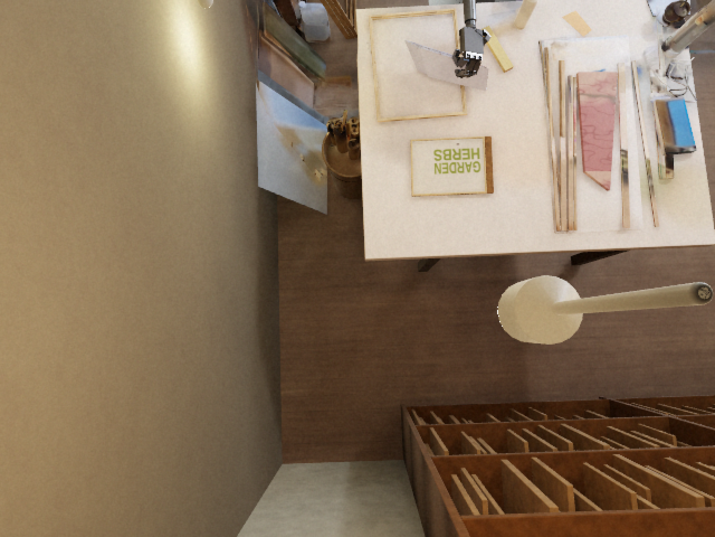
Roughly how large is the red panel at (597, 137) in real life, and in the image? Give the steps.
Actual size ≈ 51.6 cm
Edges: (597, 71), (597, 183)
Apparent size = 183 - 71 = 112 px
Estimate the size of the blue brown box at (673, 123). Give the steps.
Actual size ≈ 26.1 cm
Edges: (667, 98), (680, 154)
Apparent size = sqrt((680 - 667)^2 + (154 - 98)^2) = 57 px
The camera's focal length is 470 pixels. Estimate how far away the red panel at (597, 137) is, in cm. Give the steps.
Depth = focal length * actual size / apparent size = 470 * 51.6 / 112 = 216.5 cm
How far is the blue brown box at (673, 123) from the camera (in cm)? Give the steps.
Depth = focal length * actual size / apparent size = 470 * 26.1 / 57 = 215.2 cm
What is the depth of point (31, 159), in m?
0.791
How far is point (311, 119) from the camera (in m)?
2.988
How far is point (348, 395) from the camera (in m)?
2.915
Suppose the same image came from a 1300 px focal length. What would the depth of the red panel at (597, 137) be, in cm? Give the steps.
Depth = focal length * actual size / apparent size = 1300 * 51.6 / 112 = 598.9 cm
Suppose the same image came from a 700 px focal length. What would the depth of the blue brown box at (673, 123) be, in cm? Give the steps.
Depth = focal length * actual size / apparent size = 700 * 26.1 / 57 = 320.5 cm
